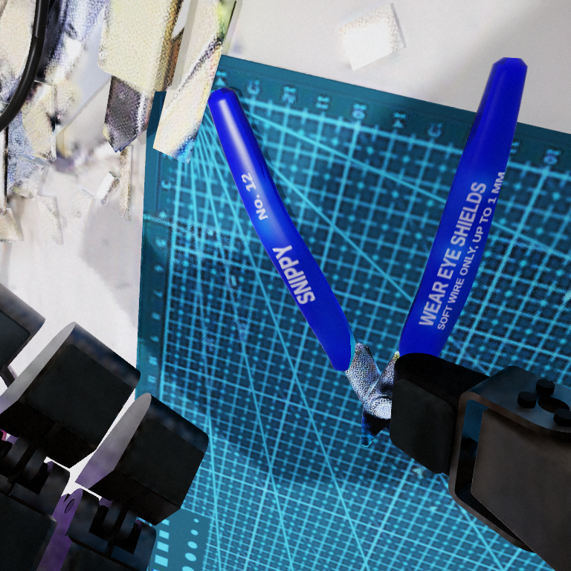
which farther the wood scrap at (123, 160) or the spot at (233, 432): the spot at (233, 432)
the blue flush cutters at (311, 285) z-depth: 146 millimetres
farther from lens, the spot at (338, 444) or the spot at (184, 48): the spot at (338, 444)
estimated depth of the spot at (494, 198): 122 millimetres
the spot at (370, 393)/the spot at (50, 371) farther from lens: the spot at (370, 393)
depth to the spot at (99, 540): 124 millimetres
